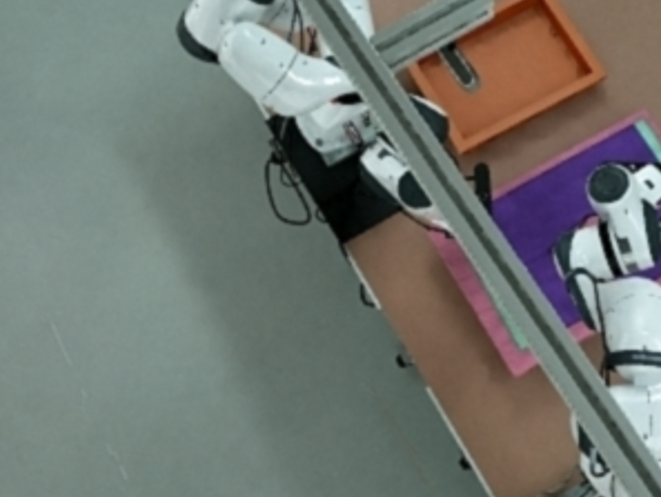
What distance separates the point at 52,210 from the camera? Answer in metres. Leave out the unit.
3.55

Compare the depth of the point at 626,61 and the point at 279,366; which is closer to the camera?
point at 626,61

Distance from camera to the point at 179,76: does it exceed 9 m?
No.

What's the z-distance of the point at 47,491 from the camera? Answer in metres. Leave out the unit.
3.27

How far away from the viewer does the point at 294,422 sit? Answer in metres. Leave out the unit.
3.24

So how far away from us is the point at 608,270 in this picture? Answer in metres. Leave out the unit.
1.99

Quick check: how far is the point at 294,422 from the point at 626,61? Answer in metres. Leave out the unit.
1.29

